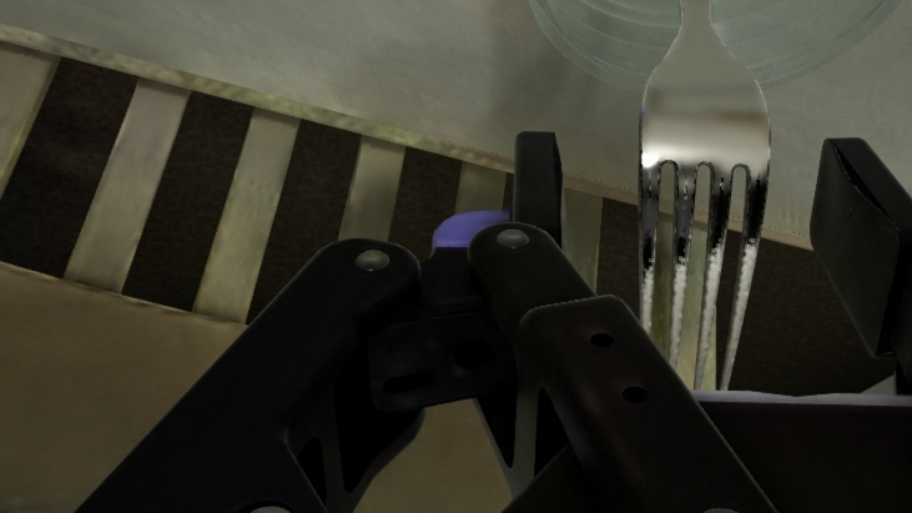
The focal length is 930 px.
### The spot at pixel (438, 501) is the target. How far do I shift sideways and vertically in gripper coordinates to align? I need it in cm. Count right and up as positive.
[-7.1, -26.9]

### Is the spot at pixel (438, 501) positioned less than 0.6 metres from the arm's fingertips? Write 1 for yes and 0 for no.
1

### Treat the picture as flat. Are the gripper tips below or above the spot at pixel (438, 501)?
above

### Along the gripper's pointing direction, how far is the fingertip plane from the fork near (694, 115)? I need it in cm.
0.6

